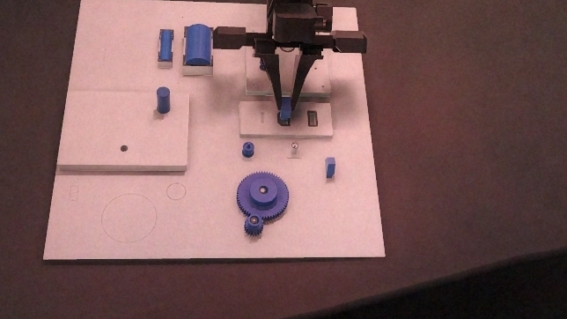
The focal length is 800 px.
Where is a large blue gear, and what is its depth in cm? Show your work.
Location: (277, 195)
Edges: (237, 188), (287, 202)
Span in pixels = √((287 − 237)² + (202 − 188)²) = 52 px
Physical span ≈ 6.2 cm
Distance from the camera = focal length × physical span ÷ span in pixels = 800 × 6.2 ÷ 52 = 95.4 cm
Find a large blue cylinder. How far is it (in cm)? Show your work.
Location: (195, 35)
Edges: (185, 43), (211, 44)
Span in pixels = √((211 − 185)² + (44 − 43)²) = 26 px
Physical span ≈ 3.3 cm
Distance from the camera = focal length × physical span ÷ span in pixels = 800 × 3.3 ÷ 26 = 101.5 cm
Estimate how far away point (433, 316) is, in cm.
100.8
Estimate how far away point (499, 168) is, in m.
1.031
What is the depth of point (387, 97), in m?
1.075
